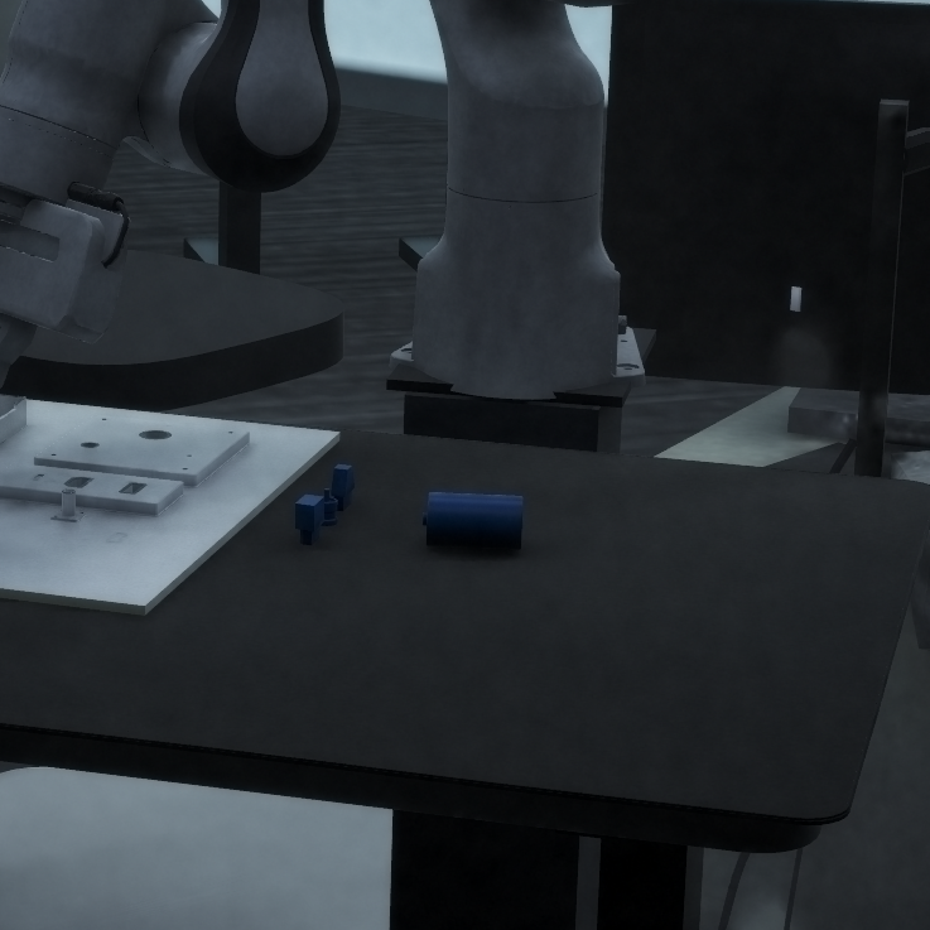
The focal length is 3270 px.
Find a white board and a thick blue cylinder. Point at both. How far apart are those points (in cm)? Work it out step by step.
White board: at (87, 543), depth ≈ 197.4 cm
Thick blue cylinder: at (461, 526), depth ≈ 198.0 cm
Gap across the image ≈ 22.6 cm
Depth gap = 198.0 − 197.4 = 0.6 cm
Straight-line distance = √(gap across the image² + depth gap²) = √(22.6² + 0.6²) = 22.6 cm
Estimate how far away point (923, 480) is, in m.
2.821
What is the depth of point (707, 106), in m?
2.954
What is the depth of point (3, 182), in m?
2.022
